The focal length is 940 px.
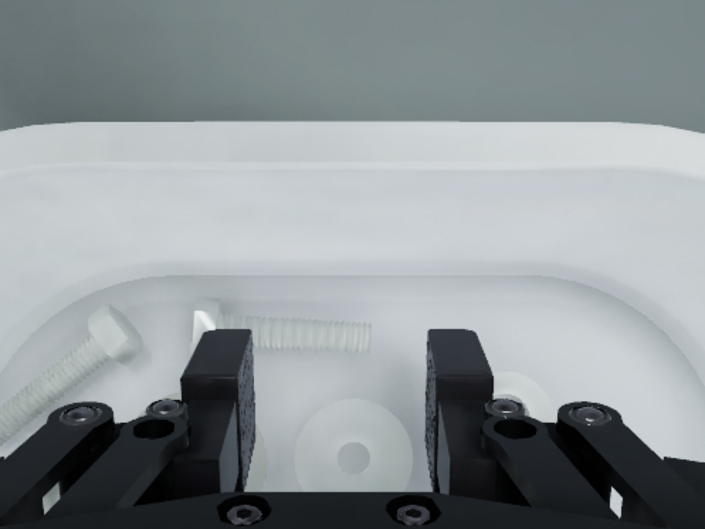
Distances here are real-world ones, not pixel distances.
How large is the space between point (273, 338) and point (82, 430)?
0.059m

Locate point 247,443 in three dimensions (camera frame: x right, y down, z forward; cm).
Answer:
(-1.5, 2.5, 13.4)

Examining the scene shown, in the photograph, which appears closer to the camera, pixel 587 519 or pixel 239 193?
pixel 587 519

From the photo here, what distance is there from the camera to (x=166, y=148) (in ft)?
0.373

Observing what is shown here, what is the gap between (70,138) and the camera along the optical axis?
0.114 metres

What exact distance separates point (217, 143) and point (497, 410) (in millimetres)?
47

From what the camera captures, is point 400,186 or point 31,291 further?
point 31,291

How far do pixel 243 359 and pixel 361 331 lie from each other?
4.1 cm

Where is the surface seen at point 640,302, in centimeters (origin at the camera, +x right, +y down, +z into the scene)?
(5.3, 0.7, 17.1)

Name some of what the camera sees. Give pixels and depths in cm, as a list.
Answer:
- bolt [352,339]: 16.7 cm

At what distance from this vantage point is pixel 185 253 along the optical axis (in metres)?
0.162

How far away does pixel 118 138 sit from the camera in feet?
0.373

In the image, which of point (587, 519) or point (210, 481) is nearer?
point (587, 519)

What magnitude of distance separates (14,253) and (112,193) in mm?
27

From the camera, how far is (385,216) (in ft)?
0.454

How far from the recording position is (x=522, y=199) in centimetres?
12.8

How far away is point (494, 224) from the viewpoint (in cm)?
14.4

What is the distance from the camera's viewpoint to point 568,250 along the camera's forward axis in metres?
0.159
